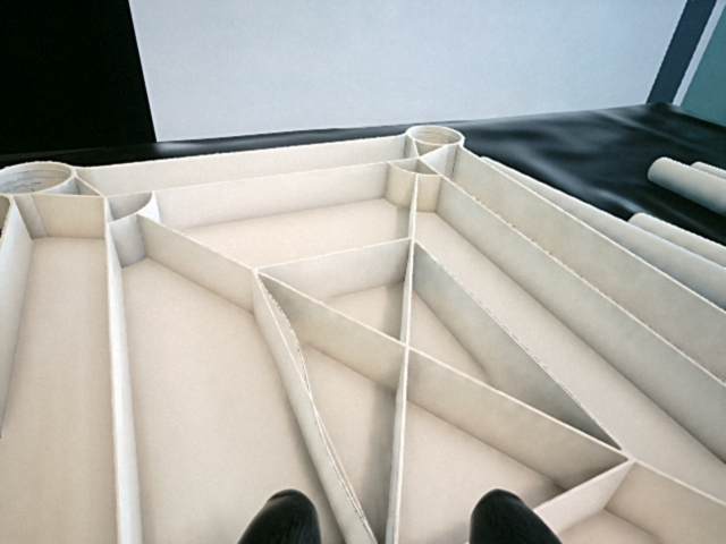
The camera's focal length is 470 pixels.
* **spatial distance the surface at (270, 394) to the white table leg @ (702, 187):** 45.8 cm
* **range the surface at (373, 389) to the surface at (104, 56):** 50.4 cm
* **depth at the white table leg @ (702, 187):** 45.4 cm
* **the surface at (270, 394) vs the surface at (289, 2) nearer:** The surface at (270, 394)
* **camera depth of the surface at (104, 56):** 52.1 cm
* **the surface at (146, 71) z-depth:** 54.2 cm
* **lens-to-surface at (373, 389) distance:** 24.8 cm
